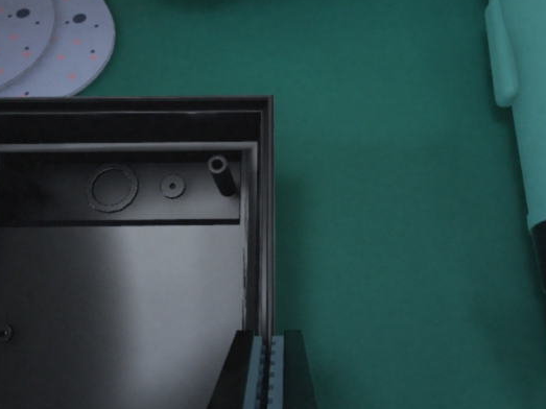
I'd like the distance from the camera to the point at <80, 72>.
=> 216 mm.
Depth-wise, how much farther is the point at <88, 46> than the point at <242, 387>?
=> 137 mm.
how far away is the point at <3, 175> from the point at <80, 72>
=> 91 mm.
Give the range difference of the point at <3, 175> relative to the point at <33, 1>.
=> -88 mm.
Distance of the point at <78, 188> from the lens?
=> 167 mm.
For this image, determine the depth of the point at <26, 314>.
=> 143 mm.
